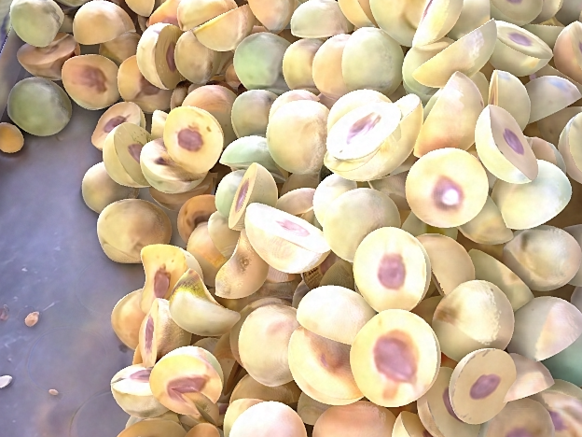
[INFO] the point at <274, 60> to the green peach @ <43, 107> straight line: 27.2 centimetres.
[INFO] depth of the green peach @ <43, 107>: 81.3 centimetres.
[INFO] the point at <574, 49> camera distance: 61.5 centimetres.
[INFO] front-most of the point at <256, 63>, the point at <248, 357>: The point at <248, 357>.
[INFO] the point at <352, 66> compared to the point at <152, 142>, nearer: The point at <352, 66>.
